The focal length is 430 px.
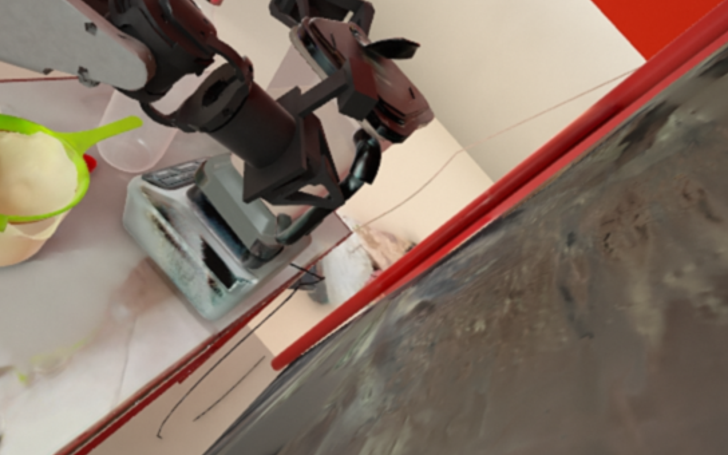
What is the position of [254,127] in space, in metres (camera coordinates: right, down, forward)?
(-0.086, -0.078, 0.334)

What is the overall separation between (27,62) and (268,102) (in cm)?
15.4

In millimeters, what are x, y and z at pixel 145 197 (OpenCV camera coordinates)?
(-299, -41, 578)

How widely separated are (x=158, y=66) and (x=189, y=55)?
23mm

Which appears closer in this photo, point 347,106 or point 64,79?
point 347,106

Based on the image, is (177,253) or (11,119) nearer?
(11,119)

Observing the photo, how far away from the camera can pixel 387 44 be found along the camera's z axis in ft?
1.482

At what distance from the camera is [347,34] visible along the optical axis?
0.476 m

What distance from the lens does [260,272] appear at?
57.9 centimetres

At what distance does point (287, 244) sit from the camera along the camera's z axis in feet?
1.651

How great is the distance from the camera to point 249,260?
558 millimetres

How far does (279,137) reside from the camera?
0.351 meters

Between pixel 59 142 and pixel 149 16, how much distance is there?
0.346m

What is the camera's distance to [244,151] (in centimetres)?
34.8

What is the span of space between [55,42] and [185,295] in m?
0.452

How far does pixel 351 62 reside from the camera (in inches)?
13.51

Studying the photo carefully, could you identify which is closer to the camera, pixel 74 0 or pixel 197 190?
pixel 74 0
